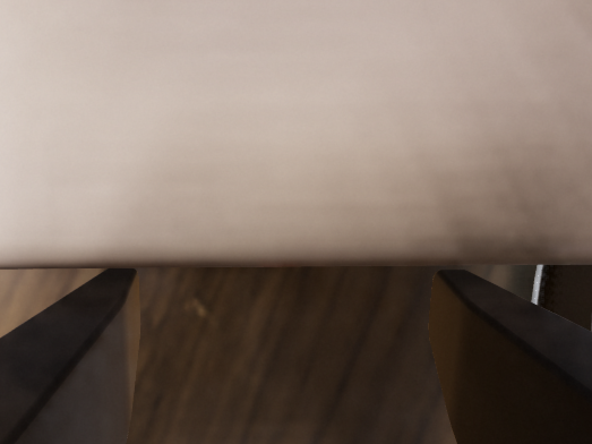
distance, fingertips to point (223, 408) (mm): 68
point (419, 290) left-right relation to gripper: right
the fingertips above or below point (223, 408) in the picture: above
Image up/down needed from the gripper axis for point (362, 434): down
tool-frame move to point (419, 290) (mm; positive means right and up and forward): 33, -27, 54
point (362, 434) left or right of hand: right
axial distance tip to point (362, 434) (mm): 43
